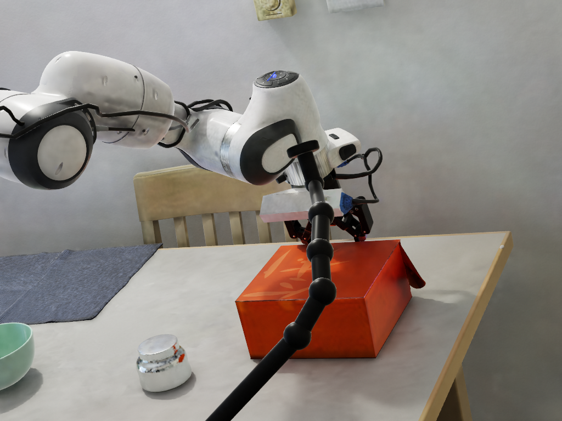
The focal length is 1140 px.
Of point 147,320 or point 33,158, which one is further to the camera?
point 147,320

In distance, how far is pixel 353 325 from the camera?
5.526 ft

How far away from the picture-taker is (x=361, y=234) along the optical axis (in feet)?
6.066

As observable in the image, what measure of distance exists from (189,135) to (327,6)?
0.522 meters

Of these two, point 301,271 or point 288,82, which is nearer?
point 288,82

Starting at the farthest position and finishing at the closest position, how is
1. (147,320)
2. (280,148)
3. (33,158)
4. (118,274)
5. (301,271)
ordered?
(118,274) → (147,320) → (301,271) → (280,148) → (33,158)

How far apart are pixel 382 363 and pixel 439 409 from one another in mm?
134

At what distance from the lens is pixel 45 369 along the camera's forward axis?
1.912 metres

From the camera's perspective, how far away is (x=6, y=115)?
1.382 metres

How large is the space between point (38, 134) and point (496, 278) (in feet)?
2.887

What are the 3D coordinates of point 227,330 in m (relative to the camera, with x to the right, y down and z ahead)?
(-0.089, 0.201, 1.894)

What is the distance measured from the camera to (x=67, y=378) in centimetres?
186.1

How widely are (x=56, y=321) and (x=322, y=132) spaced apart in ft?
2.170

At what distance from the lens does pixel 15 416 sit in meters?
1.776

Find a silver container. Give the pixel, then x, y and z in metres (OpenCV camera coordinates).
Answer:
(150, 377), at (-0.199, 0.256, 1.736)

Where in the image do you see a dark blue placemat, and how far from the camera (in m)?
(66, 279), 2.267 m

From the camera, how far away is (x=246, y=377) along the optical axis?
1.191m

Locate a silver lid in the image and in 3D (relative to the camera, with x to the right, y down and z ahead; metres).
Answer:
(164, 343), at (-0.179, 0.205, 1.753)

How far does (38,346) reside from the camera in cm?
200.5

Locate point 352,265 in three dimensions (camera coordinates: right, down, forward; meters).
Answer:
(0.111, 0.086, 1.771)
